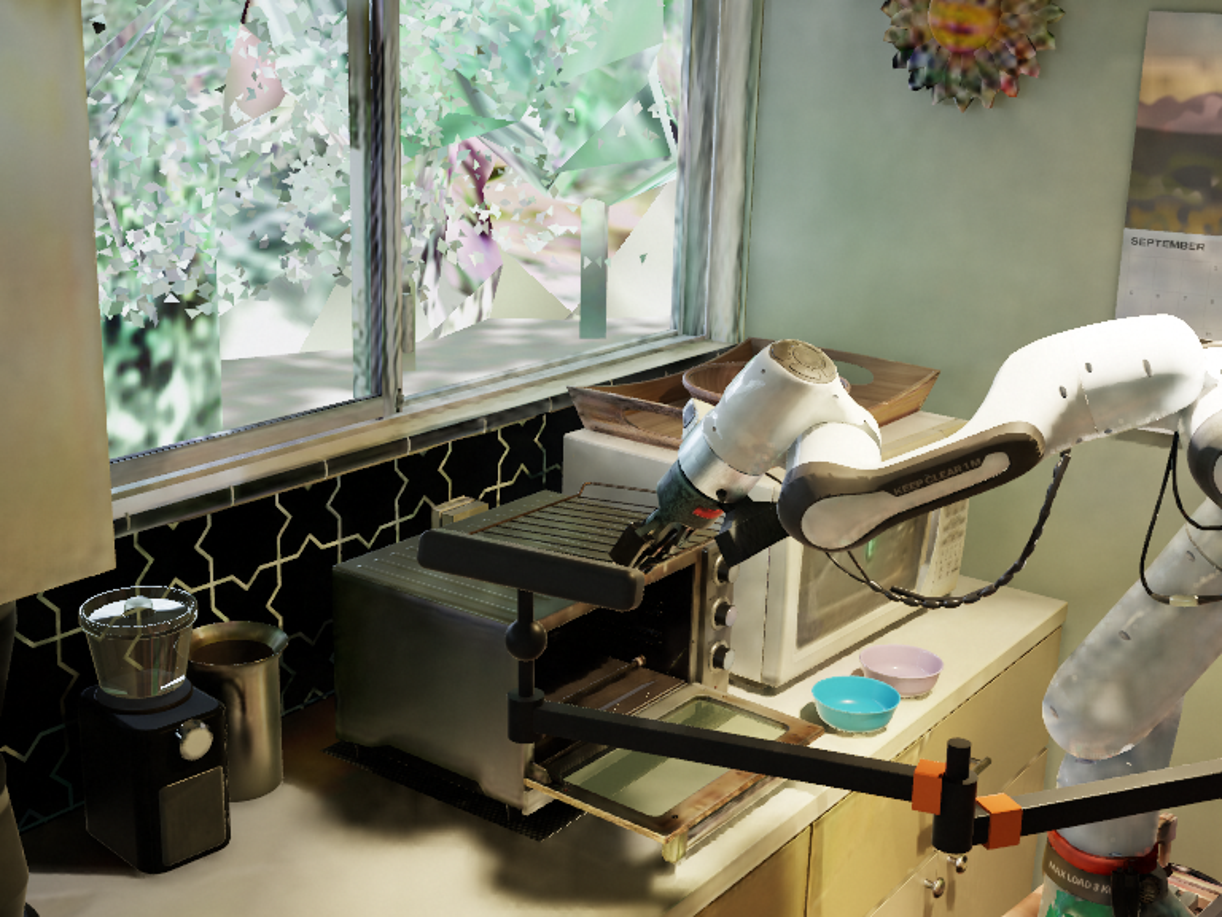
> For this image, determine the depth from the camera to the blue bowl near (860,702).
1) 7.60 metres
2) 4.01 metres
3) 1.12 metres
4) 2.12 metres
4
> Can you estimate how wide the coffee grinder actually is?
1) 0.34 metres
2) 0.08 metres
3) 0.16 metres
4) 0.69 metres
3
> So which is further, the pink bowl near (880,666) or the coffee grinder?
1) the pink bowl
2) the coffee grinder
1
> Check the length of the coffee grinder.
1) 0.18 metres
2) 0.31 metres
2
